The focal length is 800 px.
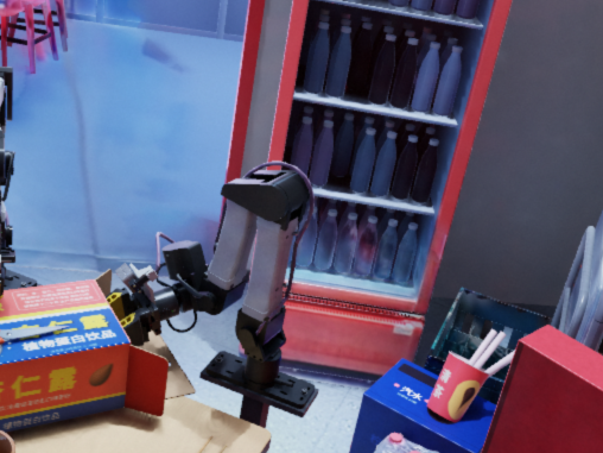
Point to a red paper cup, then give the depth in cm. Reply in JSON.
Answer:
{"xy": [454, 384], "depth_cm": 196.5}

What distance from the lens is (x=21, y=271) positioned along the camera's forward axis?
3.11m

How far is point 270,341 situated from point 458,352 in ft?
3.71

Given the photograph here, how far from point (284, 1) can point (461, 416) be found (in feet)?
5.15

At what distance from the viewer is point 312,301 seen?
8.660 feet

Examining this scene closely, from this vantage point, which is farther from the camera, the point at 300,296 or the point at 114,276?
the point at 114,276

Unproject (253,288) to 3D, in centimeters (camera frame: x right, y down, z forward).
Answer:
(-8.4, 10.8, 141.1)

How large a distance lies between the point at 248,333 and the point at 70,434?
0.34 m

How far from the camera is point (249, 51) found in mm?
2864

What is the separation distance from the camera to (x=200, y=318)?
3021 millimetres

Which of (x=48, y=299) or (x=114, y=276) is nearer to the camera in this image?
(x=48, y=299)

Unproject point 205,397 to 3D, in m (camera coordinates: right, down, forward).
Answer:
(-0.310, 0.555, 2.614)

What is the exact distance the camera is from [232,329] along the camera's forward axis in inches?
117.53

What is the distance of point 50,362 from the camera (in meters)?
1.28

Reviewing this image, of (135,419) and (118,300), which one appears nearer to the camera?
(135,419)

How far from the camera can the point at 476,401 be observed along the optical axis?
2072 mm

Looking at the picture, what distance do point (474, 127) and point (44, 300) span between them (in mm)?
1409

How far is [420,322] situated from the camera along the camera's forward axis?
8.694 ft
